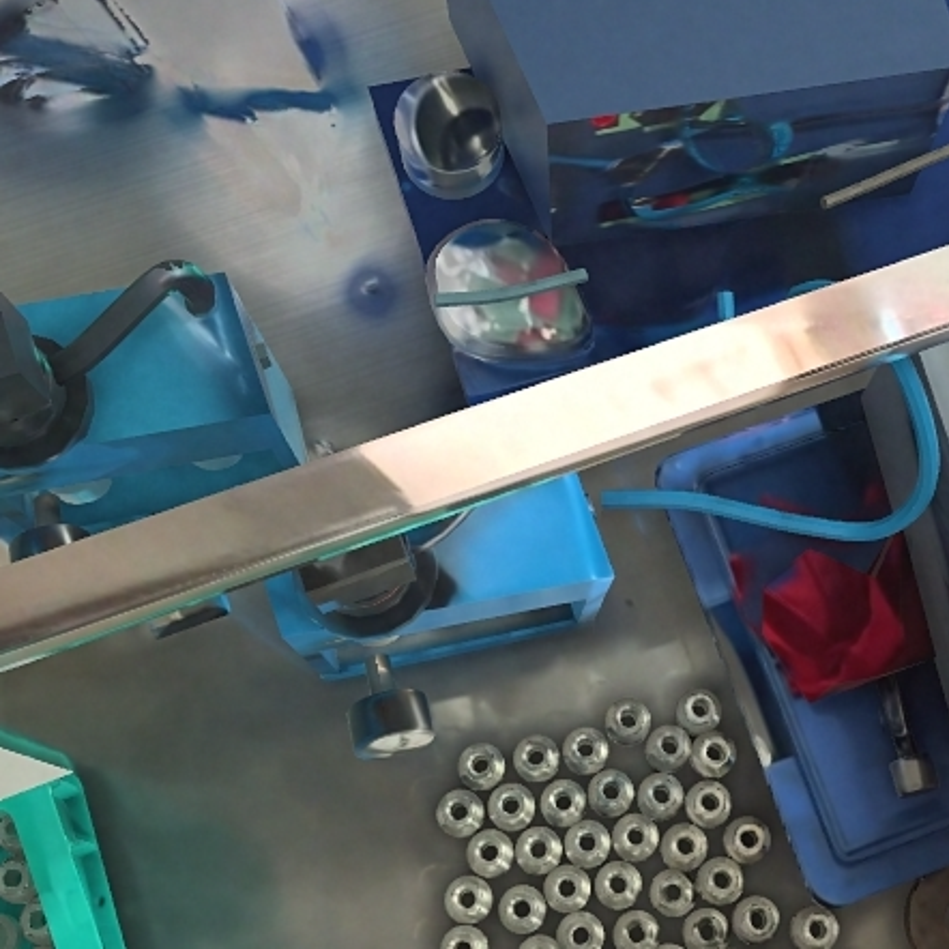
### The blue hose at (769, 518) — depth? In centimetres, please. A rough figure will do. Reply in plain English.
It's 96 centimetres away.

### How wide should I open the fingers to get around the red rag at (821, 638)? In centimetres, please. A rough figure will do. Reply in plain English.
10 centimetres, roughly.

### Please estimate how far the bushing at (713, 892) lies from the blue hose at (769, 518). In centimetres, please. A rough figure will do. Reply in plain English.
Best guess: 26 centimetres.

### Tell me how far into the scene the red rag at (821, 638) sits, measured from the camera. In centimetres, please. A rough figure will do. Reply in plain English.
102 centimetres from the camera.

